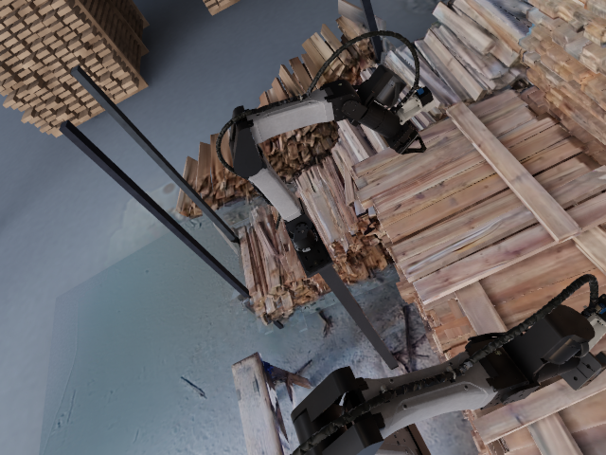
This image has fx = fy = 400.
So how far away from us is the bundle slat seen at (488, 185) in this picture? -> Approximately 1008 mm
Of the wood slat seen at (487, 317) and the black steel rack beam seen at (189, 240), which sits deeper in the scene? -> The black steel rack beam
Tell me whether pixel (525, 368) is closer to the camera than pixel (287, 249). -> Yes
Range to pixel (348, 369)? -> Approximately 485 mm
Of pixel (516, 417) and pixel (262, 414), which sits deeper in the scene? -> Pixel (262, 414)
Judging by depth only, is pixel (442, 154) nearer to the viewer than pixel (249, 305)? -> Yes
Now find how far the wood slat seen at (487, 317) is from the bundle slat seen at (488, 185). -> Approximately 343 mm
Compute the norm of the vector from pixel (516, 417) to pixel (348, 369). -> Approximately 441 mm
